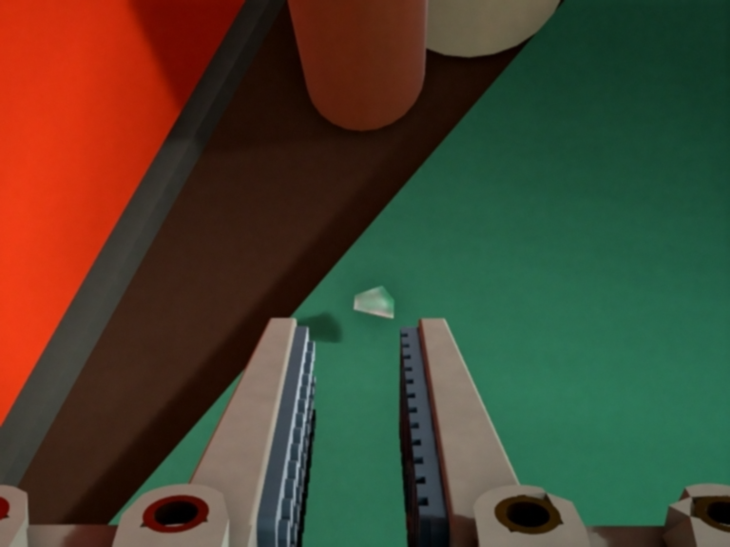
the surface at x=482, y=21 from fingertips, gripper axes (centimetres): right: 3.7, up: 5.0, forward: 14.5
gripper lateral delta to the small white scrap (centimetres): right: 0.3
the surface at x=316, y=57 lateral position vs fingertips (centimetres): left: 1.2
Euclidean distance to the surface at x=361, y=125 from fingertips (centimetres): 14.8
Vertical gripper aim correction toward the surface at x=316, y=57 (wrist cam): up
forward distance from the jaw tips along the gripper's pointing direction to the small white scrap (centimetres): 8.3
fingertip plane to the surface at x=316, y=57 (centimetres): 12.0
